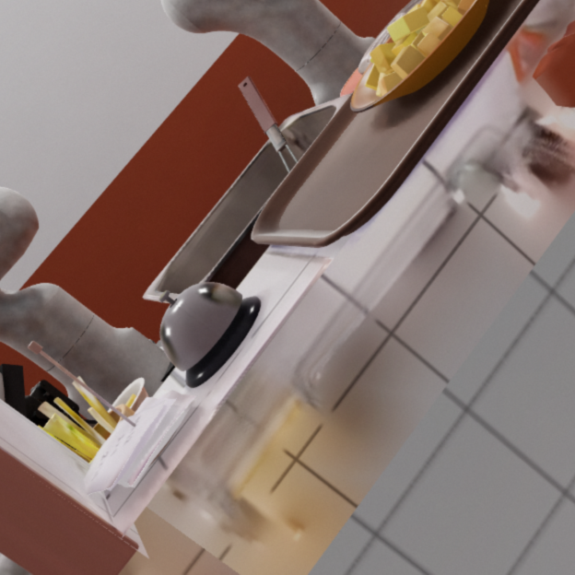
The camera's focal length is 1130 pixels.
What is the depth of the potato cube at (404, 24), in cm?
99.9
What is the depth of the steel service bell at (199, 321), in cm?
91.6
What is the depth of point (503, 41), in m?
0.889
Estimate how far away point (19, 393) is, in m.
1.290
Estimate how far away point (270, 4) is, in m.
1.781
